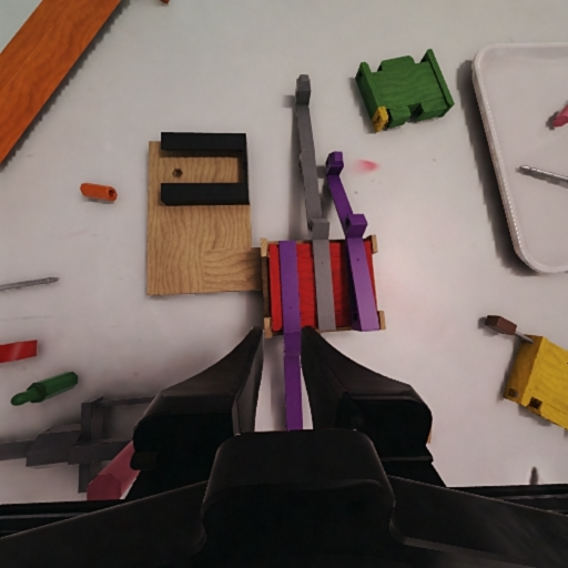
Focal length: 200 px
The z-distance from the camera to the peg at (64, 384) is 156 millimeters.
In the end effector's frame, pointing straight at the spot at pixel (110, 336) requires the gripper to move down.
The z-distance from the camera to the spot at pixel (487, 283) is 206 millimeters.
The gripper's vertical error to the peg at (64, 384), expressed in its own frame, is 54 millimeters down.
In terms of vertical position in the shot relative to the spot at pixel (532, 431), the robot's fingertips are further up.
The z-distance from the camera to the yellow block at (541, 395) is 184 millimeters.
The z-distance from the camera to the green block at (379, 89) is 204 millimeters.
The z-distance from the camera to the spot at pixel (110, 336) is 173 millimeters.
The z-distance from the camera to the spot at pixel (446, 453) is 185 millimeters.
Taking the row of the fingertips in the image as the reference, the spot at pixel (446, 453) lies below it.
